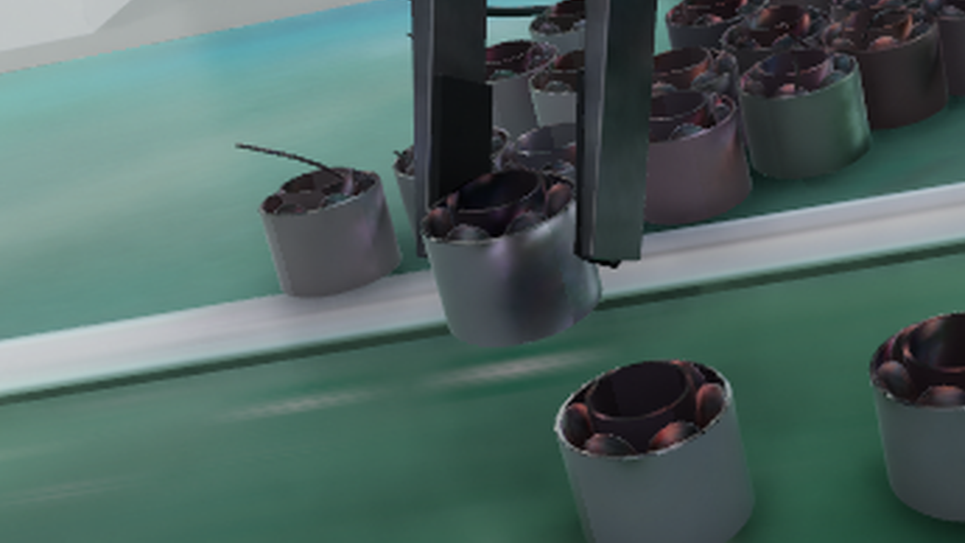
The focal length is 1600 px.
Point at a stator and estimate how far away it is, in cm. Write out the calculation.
Pixel: (476, 258)
Opposite edges: (433, 278), (576, 240)
Apparent size = sqrt((576 - 433)^2 + (278 - 240)^2) = 148 px
True size ≈ 4.1 cm
Depth = focal length * true size / apparent size = 1600 * 4.1 / 148 = 44.3 cm
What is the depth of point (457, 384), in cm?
50.1
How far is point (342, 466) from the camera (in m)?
0.471
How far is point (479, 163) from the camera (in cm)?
47.6
